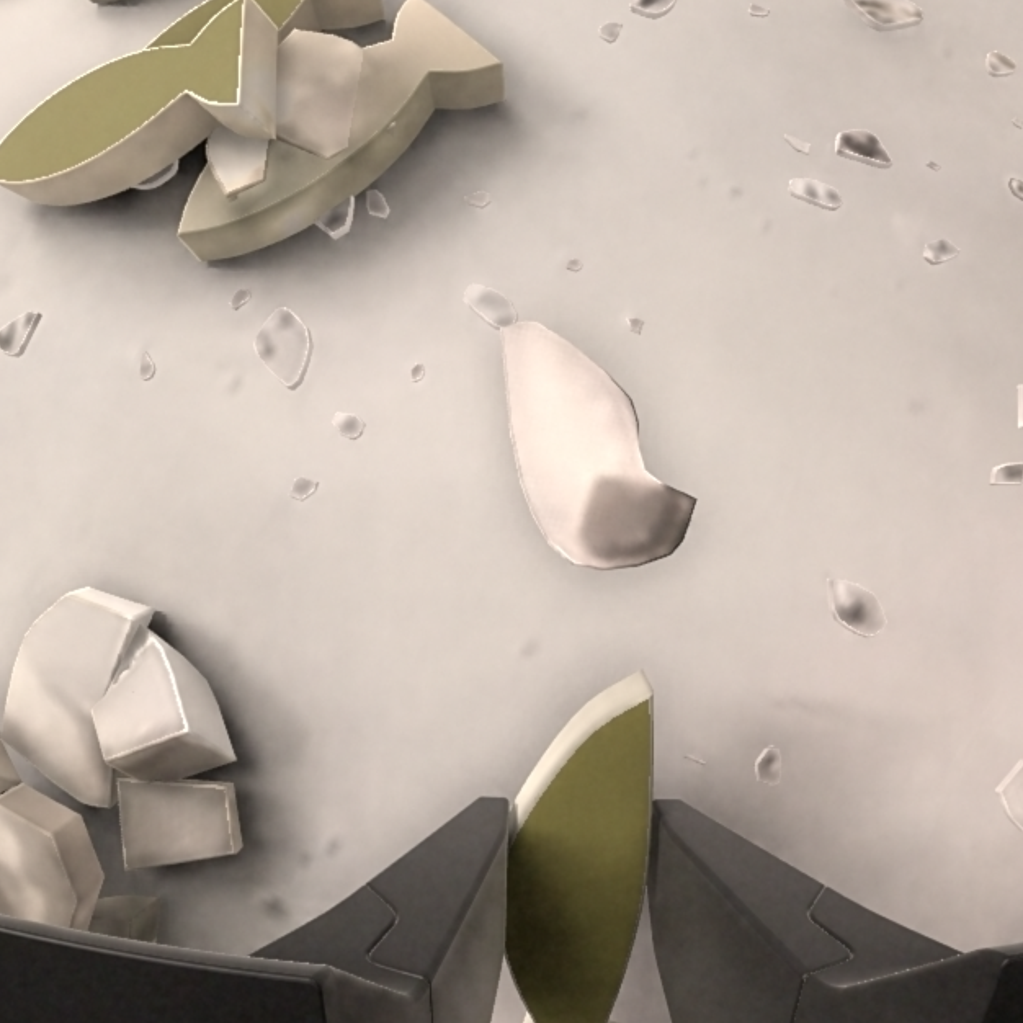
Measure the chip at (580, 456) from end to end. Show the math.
Real size ≈ 4.1 cm
Endpoints: (500, 334), (649, 562)
Apparent size = √((649 - 500)² + (562 - 334)²) = 272 px
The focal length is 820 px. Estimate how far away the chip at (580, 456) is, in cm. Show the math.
Depth = focal length · real size / apparent size = 820 · 4.1 / 272 = 12.4 cm
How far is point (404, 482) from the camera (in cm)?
12.5
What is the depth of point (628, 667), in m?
0.12
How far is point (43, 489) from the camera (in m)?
0.12
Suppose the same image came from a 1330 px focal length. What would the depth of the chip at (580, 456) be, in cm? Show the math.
Depth = focal length · real size / apparent size = 1330 · 4.1 / 272 = 20.0 cm
